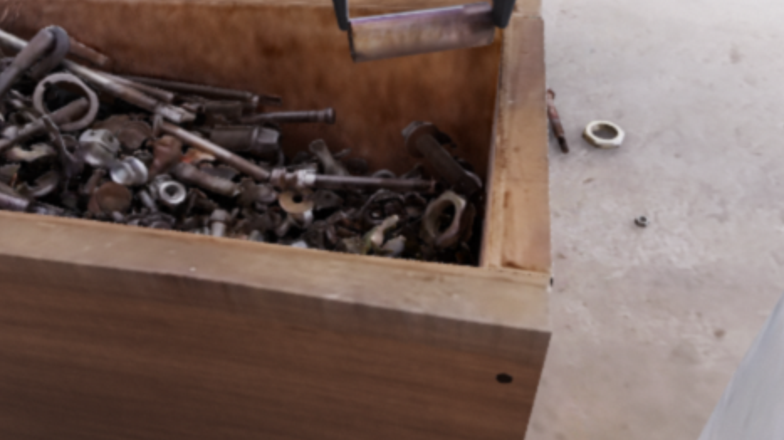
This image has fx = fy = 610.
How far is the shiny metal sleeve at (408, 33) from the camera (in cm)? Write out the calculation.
Physical span ≈ 6.3 cm
Edges: (349, 41), (493, 23)
Apparent span = sqrt((493 - 349)^2 + (41 - 23)^2) = 145 px
Depth = focal length * physical span / apparent span = 610 * 6.3 / 145 = 26.5 cm
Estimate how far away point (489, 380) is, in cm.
21.8
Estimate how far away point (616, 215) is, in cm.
50.8
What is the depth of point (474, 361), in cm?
21.1
